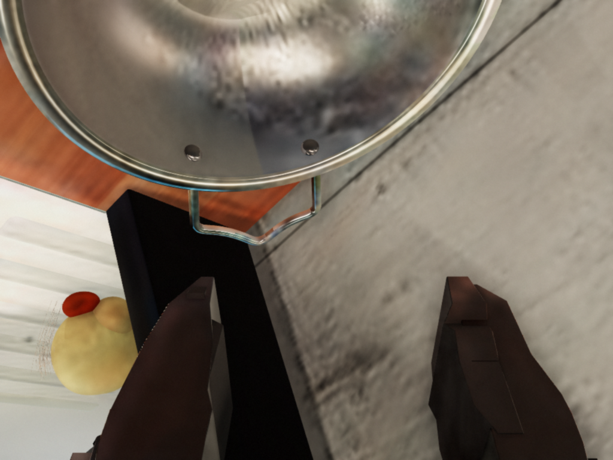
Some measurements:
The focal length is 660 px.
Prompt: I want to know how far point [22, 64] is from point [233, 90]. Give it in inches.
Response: That's roughly 2.2 in.

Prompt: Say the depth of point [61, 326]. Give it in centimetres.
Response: 21.7 cm, roughly.

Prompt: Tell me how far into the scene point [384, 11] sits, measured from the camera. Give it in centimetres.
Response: Around 15.5 cm.

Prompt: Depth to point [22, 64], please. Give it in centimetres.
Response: 11.6 cm, roughly.

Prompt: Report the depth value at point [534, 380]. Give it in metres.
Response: The depth is 0.111 m.

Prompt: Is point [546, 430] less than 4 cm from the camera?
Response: no

